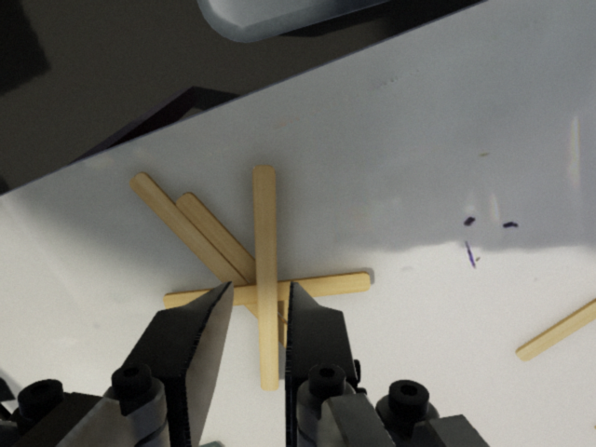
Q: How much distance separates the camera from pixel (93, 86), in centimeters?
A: Pixel (93, 86) sits about 82.9 centimetres away.
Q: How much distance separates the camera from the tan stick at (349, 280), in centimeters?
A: The tan stick at (349, 280) sits about 18.6 centimetres away.
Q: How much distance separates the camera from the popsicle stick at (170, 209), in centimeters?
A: The popsicle stick at (170, 209) sits about 17.4 centimetres away.
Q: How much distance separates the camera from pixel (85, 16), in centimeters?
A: Pixel (85, 16) sits about 77.7 centimetres away.
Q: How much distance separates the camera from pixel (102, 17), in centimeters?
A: Pixel (102, 17) sits about 77.7 centimetres away.
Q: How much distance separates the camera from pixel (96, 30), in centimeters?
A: Pixel (96, 30) sits about 78.7 centimetres away.
